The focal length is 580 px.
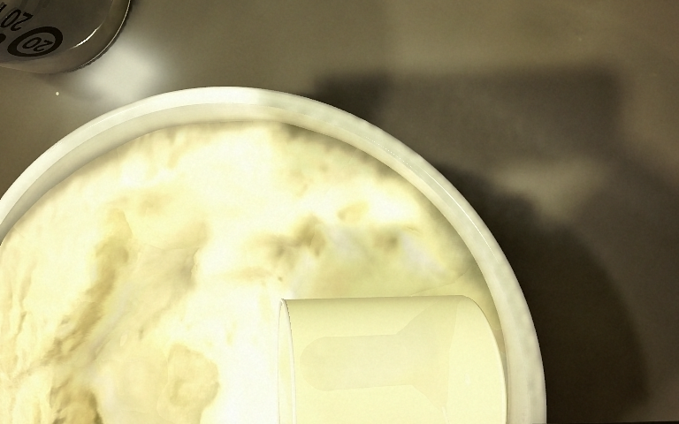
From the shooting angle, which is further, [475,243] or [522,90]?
[522,90]

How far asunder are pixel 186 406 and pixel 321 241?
0.069 meters

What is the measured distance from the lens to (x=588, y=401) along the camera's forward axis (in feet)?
0.673

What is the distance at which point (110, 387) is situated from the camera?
172 mm

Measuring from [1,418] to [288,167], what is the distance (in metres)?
0.107

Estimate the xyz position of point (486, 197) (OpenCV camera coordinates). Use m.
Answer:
(0.052, -0.005, 0.208)

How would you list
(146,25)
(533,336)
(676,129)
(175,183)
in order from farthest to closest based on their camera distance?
(146,25)
(676,129)
(175,183)
(533,336)

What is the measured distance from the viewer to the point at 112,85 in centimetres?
22.9

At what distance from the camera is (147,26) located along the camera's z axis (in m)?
0.226

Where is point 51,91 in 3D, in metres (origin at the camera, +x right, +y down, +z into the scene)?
(-0.115, -0.048, 0.233)

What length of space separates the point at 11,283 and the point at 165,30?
0.112m

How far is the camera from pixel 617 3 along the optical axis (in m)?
0.199

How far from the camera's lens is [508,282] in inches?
5.54

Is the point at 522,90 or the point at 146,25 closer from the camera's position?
the point at 522,90

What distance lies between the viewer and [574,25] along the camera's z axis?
202 millimetres

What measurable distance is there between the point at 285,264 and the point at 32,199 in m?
0.074

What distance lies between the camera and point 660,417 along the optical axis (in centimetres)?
20.2
